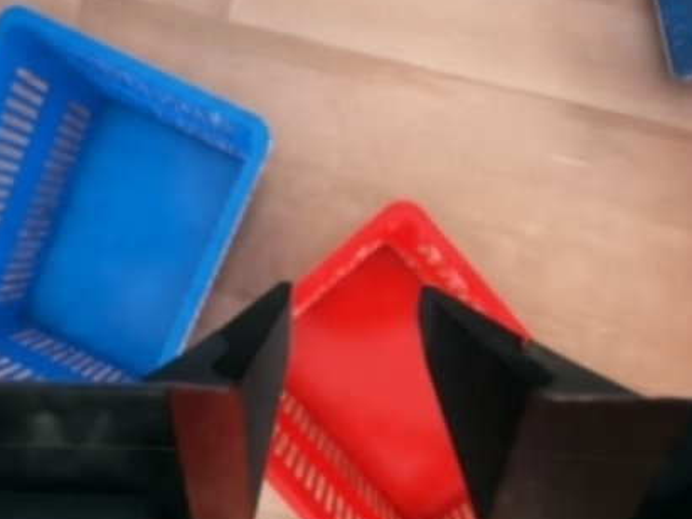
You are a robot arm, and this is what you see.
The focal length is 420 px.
The side of the gripper that the blue basket located at (125, 224) is on is the left.
To center on point (155, 29), the arm must translate left.
Projected onto the approach axis, the distance from the fingertips to the blue basket located at (125, 224) comes to 10.9 cm.
The along-axis distance from the fingertips to point (155, 29) works out to 14.9 cm.
